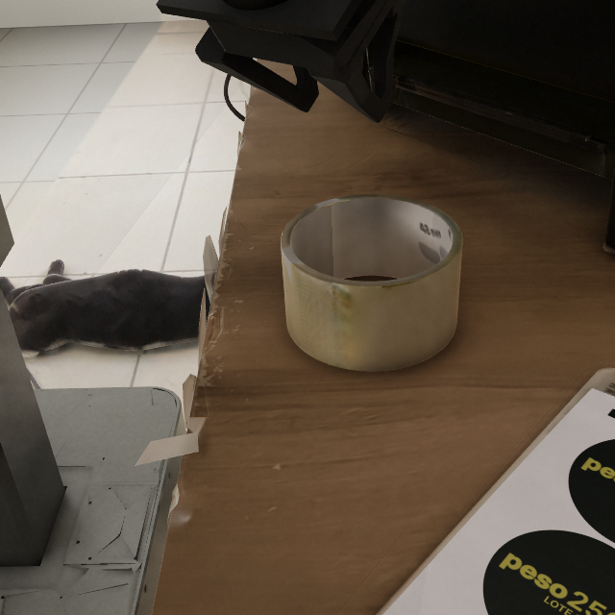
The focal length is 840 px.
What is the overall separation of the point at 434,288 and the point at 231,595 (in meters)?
0.165

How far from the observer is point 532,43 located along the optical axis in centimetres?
50.4

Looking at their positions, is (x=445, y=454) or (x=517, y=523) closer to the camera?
(x=517, y=523)

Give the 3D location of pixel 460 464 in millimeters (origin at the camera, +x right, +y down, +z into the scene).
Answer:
(65, 66, 353)

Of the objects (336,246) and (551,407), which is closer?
(551,407)

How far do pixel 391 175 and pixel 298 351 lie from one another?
0.658 feet

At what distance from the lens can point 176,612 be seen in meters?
0.301

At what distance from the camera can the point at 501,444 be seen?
0.361 metres

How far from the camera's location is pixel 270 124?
2.151 ft

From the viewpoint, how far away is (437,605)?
0.961ft

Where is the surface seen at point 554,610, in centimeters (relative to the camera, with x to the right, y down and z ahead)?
(8.6, 10.5, 29.1)

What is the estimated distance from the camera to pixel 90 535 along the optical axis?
0.990m

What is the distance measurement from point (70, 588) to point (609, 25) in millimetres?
792

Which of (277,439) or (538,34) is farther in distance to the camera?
(538,34)

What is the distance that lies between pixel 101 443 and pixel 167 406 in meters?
0.105

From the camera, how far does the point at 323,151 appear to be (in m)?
0.611

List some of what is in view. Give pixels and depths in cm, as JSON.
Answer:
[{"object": "white tape strip", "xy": [158, 451], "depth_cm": 36.4}, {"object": "wide tape roll", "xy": [314, 276], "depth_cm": 38.5}]

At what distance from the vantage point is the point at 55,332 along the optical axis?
1.627 m
